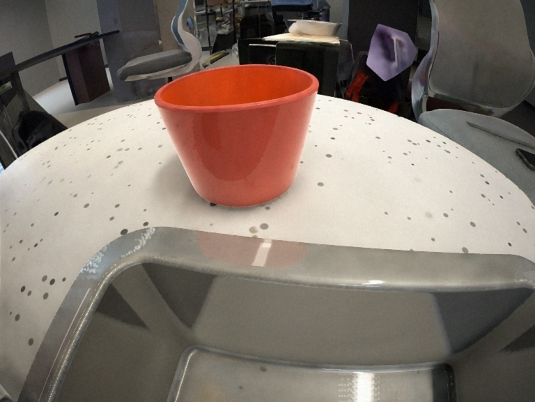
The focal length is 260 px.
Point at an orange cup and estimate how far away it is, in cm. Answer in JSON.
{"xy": [207, 122], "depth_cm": 6.5}
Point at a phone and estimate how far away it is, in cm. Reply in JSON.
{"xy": [531, 164], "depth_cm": 30.0}
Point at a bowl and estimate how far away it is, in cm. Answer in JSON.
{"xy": [310, 28], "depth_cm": 73.6}
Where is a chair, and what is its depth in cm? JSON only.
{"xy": [135, 70], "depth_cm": 113.8}
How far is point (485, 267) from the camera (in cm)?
6.5
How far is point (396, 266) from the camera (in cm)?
7.0
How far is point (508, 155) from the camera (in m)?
0.34
